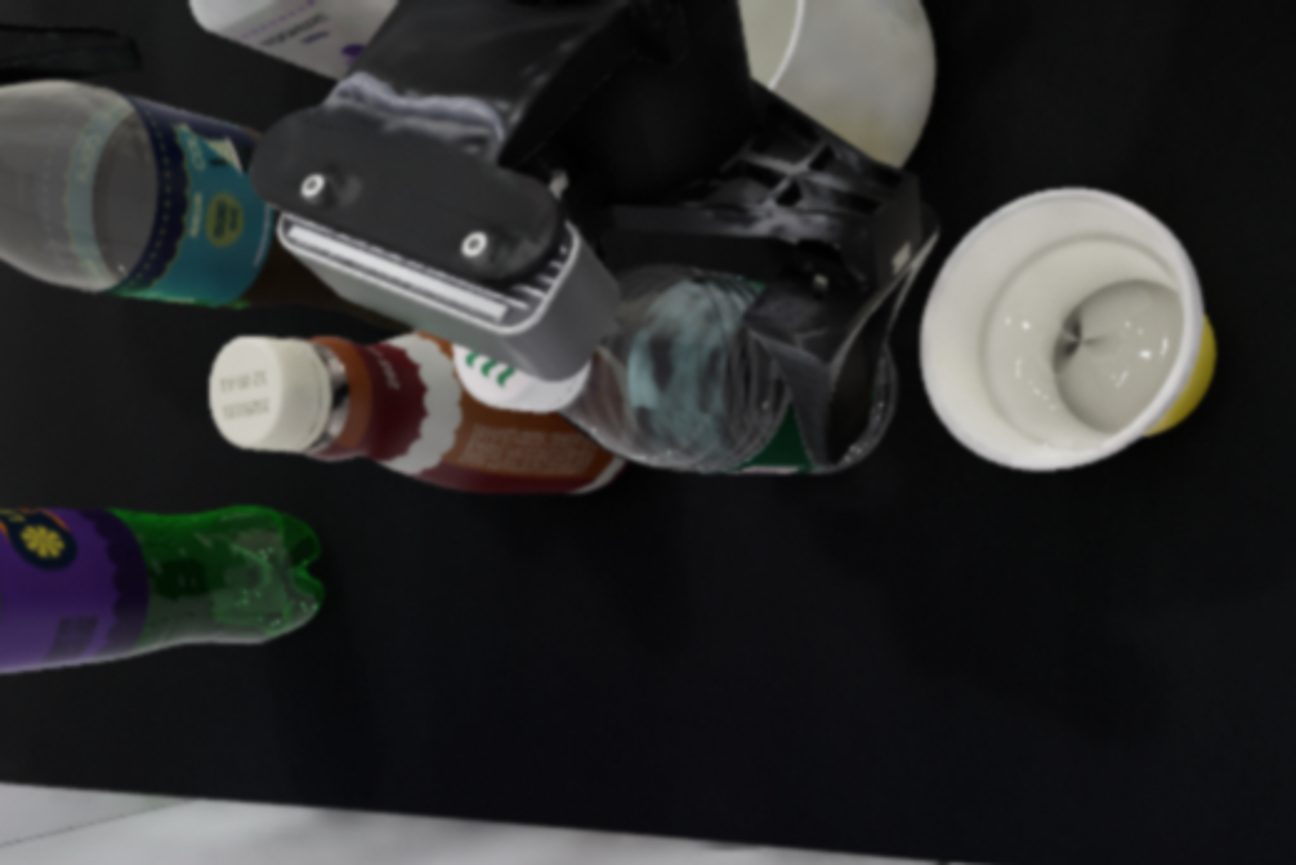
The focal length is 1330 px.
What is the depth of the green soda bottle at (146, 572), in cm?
54.7
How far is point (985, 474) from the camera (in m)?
0.45
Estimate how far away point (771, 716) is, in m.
0.50
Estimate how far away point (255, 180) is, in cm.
27.7
